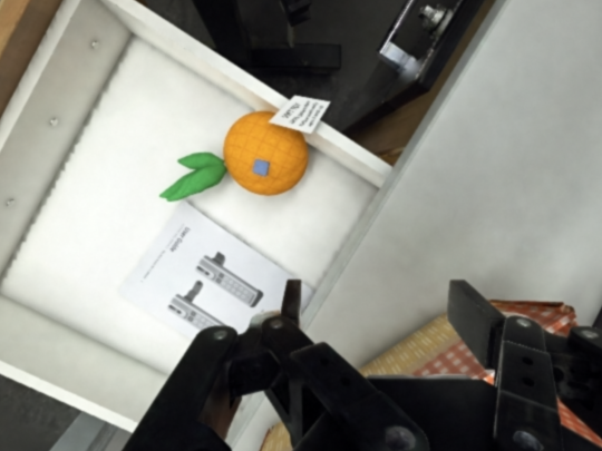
[request] As seen in the photo, which lies farther from the camera: the knob seen at (428, 17) or pixel (571, 270)?
[reply] Farther: the knob seen at (428, 17)
[request] Measure pixel (518, 276) to the knob seen at (428, 17), straight line.
[reply] About 35.9 cm apart.
[request] In this picture, how far from the camera is pixel (535, 125)?
[reply] It's roughly 27.9 cm from the lens.
[request] Tell me the distance from the viewpoint to pixel (518, 276).
[reply] Roughly 29.9 cm.
